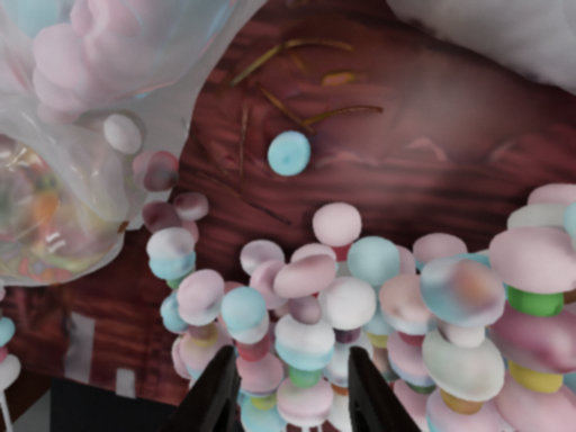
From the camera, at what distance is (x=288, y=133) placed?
16.5 centimetres

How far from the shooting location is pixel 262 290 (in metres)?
0.146

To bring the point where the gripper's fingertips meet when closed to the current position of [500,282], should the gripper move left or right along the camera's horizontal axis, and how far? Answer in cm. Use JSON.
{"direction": "right", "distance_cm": 8.0}

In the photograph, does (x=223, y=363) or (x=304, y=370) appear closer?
(x=223, y=363)

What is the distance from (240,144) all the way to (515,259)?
0.504 feet

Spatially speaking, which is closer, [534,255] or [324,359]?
[534,255]

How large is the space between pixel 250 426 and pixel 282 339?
69mm

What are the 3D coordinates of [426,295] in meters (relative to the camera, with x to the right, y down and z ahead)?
(0.058, 0.033, 0.112)

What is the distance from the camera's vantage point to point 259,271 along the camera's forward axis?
154 millimetres

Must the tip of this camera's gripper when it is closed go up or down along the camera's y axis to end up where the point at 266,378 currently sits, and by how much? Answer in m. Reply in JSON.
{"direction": "down", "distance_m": 0.037}

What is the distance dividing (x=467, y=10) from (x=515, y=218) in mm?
110

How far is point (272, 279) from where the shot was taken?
148mm

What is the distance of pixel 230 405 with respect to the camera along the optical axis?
3.17 inches

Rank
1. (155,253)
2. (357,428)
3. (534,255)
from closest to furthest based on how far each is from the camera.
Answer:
(357,428), (534,255), (155,253)

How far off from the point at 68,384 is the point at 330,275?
2.388ft

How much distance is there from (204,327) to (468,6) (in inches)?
8.05

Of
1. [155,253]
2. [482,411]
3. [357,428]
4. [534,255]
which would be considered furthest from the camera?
[155,253]

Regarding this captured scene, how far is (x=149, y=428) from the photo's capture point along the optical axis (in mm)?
583

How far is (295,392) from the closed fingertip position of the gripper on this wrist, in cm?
6.2

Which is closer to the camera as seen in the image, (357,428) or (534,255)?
(357,428)

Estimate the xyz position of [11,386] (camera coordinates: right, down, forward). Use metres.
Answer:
(-0.608, 0.375, 0.591)

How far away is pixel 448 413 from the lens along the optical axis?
0.124 meters

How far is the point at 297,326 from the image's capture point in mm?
133

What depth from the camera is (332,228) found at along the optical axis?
159 mm

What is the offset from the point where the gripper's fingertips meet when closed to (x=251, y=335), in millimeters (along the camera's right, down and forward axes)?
(-19, 10, 39)

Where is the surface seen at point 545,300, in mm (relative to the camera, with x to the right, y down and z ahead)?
(100, 33, 104)

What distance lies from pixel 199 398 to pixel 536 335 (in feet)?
0.403
